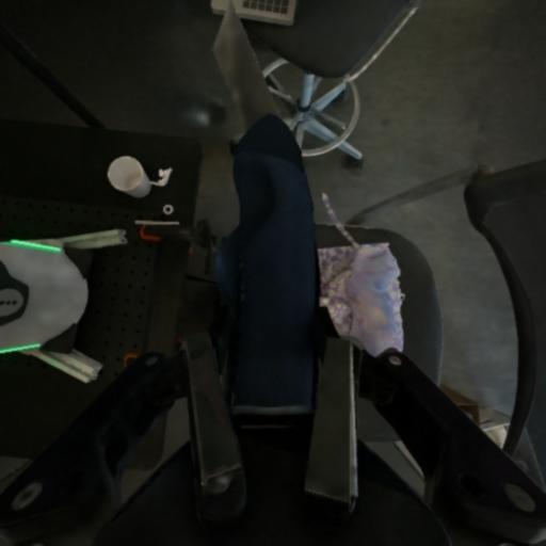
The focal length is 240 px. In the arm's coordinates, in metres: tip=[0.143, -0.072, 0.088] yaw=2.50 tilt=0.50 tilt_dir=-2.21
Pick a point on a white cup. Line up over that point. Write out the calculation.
White cup: at (125, 170)
Spot straight below the gripper: (273, 309)
Gap right in the picture ≈ -0.267 m
Gap up in the picture ≈ 0.242 m
Picture right, in the arm's axes = (cos(yaw), sin(yaw)) = (cos(2.50), sin(2.50)) = (-0.801, 0.598)
Picture up, in the arm's axes = (-sin(yaw), cos(yaw)) = (-0.598, -0.801)
Move = gap right · picture right + gap up · picture up = -0.267 · (-0.801, 0.598) + 0.242 · (-0.598, -0.801) = (0.069, -0.354) m
Target = tip + move = (0.143, -0.072) + (0.069, -0.354) = (0.212, -0.426) m
Length of the move = √(0.069² + (-0.354)²) = 0.361 m
Already lined up (within 0.02 m)? 0.361 ≥ 0.02, so no
